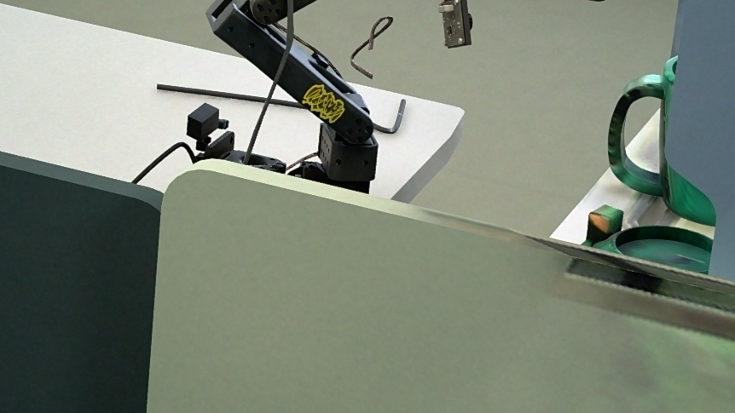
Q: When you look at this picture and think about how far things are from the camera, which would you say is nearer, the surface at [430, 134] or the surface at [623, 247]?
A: the surface at [623, 247]
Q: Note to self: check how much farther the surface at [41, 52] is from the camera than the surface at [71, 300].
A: about 0.78 metres
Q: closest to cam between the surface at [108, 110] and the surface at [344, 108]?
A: the surface at [344, 108]
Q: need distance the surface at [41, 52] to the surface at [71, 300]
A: about 0.81 metres
